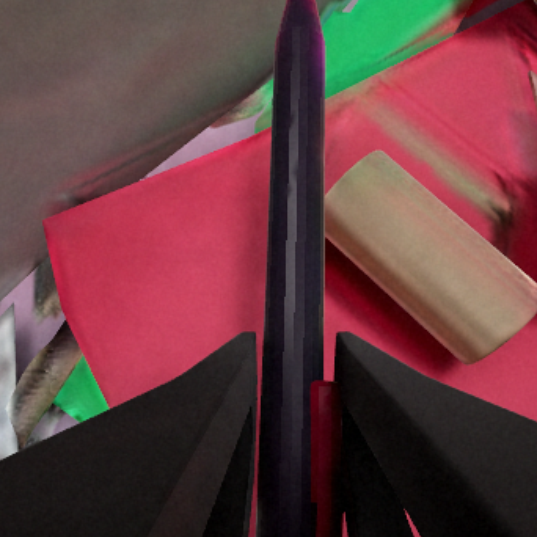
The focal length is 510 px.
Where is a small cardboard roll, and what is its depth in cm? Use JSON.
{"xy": [470, 273], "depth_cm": 14.9}
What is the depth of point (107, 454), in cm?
3.9
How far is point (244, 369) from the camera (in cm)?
7.1
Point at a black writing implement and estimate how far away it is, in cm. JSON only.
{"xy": [300, 88], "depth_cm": 10.3}
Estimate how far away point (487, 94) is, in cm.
21.3
